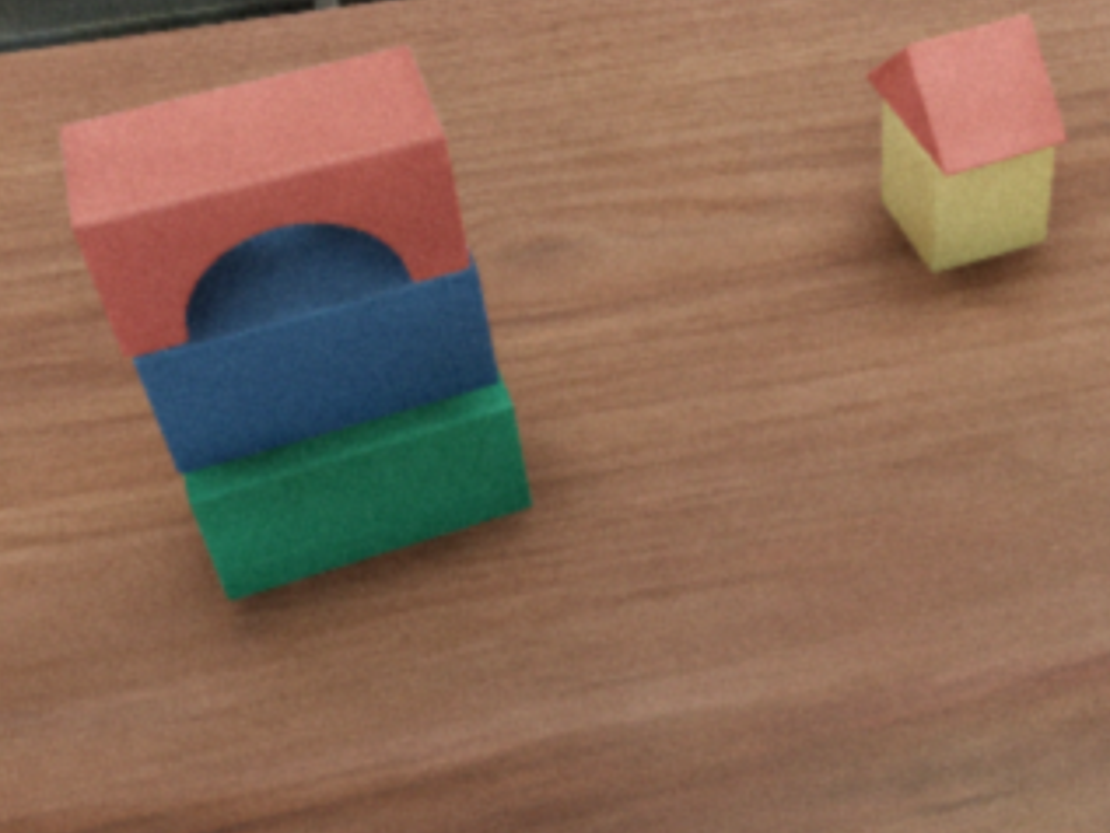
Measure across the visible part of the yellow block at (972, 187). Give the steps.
Actual span ≈ 3.8 cm
Opposite edges: (882, 187), (1049, 187)
Span in pixels = 1049 − 882 = 167 px
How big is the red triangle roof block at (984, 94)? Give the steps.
Actual span ≈ 3.2 cm
Opposite edges: (900, 118), (1046, 77)
Span in pixels = √((1046 − 900)² + (118 − 77)²) = 152 px
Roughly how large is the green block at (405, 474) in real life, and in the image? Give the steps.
Actual span ≈ 6.0 cm
Opposite edges: (203, 540), (521, 437)
Span in pixels = √((521 − 203)² + (540 − 437)²) = 334 px
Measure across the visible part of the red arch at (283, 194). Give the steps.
Actual span ≈ 5.9 cm
Opposite edges: (81, 245), (448, 154)
Span in pixels = √((448 − 81)² + (245 − 154)²) = 378 px
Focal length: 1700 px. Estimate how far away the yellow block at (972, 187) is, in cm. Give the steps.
Depth = focal length × actual span / span in pixels = 1700 × 3.8 / 167 = 38.7 cm
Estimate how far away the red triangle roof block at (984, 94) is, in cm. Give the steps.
Depth = focal length × actual span / span in pixels = 1700 × 3.2 / 152 = 35.8 cm
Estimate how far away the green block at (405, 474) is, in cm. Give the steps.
Depth = focal length × actual span / span in pixels = 1700 × 6.0 / 334 = 30.5 cm
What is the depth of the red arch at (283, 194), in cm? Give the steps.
Depth = focal length × actual span / span in pixels = 1700 × 5.9 / 378 = 26.5 cm
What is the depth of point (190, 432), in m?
0.297
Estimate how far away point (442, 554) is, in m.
0.326
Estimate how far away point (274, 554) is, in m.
0.315
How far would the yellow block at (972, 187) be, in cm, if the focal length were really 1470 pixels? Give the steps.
Depth = focal length × actual span / span in pixels = 1470 × 3.8 / 167 = 33.4 cm
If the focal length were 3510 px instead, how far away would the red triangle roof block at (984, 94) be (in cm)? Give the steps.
Depth = focal length × actual span / span in pixels = 3510 × 3.2 / 152 = 73.9 cm
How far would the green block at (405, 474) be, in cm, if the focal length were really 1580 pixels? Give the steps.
Depth = focal length × actual span / span in pixels = 1580 × 6.0 / 334 = 28.4 cm
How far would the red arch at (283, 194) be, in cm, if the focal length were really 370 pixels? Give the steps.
Depth = focal length × actual span / span in pixels = 370 × 5.9 / 378 = 5.8 cm
